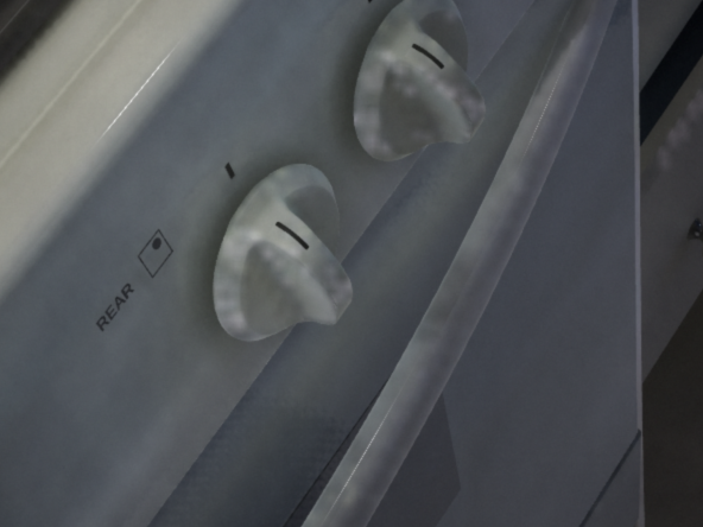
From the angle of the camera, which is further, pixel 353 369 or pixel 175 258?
pixel 353 369

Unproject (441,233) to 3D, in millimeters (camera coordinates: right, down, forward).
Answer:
(34, -11, 681)

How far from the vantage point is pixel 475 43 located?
0.618 m

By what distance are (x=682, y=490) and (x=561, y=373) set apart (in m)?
0.529

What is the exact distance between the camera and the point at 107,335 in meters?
0.508

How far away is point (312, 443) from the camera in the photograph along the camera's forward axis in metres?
0.664

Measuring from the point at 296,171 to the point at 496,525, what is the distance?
0.422 m

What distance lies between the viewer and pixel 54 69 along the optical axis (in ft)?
1.670

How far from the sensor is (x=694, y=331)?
4.790 ft

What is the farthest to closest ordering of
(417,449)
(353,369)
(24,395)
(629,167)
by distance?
(629,167) > (417,449) > (353,369) > (24,395)

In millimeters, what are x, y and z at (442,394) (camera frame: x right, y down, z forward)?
(38, 55, 760)

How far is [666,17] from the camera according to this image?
3.507 ft

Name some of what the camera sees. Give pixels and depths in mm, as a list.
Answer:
- stove knob (277, 229): 527 mm

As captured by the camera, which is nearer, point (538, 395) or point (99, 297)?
point (99, 297)

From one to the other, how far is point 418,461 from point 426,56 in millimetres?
262

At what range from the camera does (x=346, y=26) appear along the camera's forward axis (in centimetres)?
55.1

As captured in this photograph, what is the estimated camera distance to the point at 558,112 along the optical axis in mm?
669

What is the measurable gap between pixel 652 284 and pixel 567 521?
223mm
